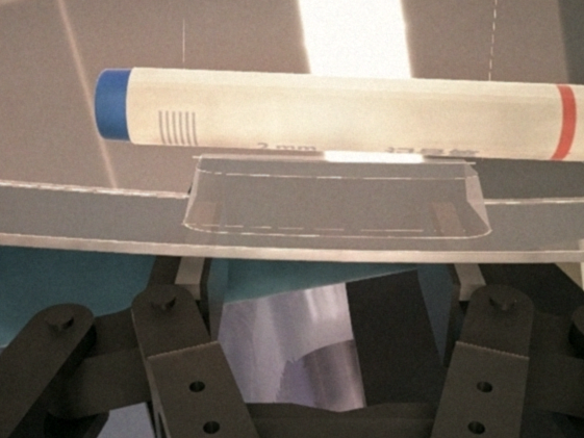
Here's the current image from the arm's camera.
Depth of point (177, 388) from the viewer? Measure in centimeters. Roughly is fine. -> About 12 cm
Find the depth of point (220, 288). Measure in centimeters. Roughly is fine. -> About 17 cm
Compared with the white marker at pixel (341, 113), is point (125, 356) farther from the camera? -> No
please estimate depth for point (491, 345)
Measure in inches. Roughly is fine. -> About 5 in
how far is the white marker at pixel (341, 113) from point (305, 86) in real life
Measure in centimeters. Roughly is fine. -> About 1 cm
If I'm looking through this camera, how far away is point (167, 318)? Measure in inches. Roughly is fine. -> About 5 in
